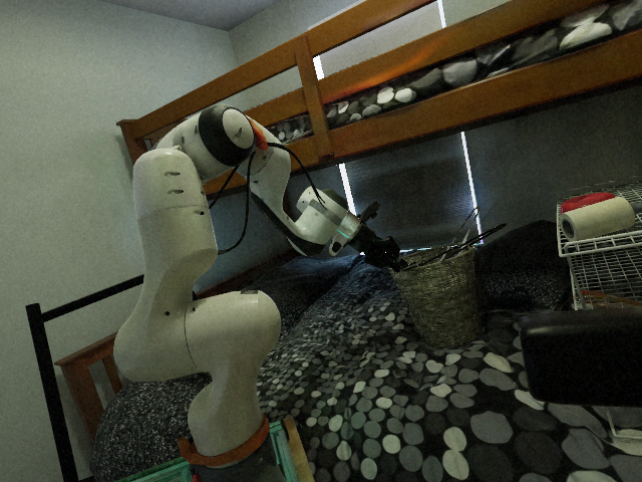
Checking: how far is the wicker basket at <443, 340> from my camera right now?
Roughly 116.5 centimetres
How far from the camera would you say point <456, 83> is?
Roughly 101.6 centimetres
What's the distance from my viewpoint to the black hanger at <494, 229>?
Roughly 101.5 centimetres
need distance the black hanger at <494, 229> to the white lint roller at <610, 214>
Roughly 32.5 centimetres
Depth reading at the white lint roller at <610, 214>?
Roughly 69.7 centimetres
